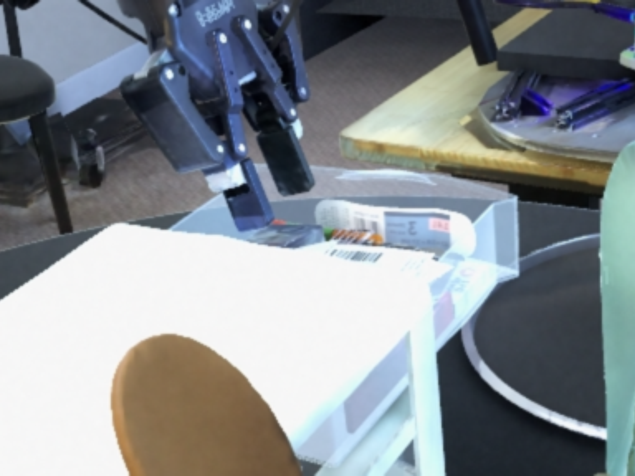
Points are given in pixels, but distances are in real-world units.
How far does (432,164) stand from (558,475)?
0.565 meters

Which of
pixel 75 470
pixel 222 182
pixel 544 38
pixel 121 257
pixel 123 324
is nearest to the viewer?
pixel 75 470

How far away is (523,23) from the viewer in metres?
1.525

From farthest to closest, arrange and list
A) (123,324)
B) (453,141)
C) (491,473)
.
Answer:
1. (453,141)
2. (491,473)
3. (123,324)

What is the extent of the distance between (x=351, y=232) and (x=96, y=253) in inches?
6.40

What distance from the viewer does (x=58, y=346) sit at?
503mm

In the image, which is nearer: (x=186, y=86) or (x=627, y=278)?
(x=627, y=278)

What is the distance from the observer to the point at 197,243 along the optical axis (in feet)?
1.873

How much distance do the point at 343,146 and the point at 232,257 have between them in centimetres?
68.3

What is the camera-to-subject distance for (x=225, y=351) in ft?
1.591

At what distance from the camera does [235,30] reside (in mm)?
625

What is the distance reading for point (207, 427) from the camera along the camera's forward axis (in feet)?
1.058

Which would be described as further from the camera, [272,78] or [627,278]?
[272,78]

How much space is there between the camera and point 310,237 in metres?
0.660

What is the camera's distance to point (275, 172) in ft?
2.199

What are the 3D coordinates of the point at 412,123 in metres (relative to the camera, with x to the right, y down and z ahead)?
(0.100, -0.120, 1.244)

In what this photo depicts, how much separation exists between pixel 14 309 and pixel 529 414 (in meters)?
0.326

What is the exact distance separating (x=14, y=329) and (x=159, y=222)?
0.496m

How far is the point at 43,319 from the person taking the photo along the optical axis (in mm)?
525

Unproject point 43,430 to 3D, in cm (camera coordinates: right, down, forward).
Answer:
(-10.3, 7.3, 44.6)

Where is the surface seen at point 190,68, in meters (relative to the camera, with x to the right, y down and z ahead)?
(-0.064, -0.086, 0.597)

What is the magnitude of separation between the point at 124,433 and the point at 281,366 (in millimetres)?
181
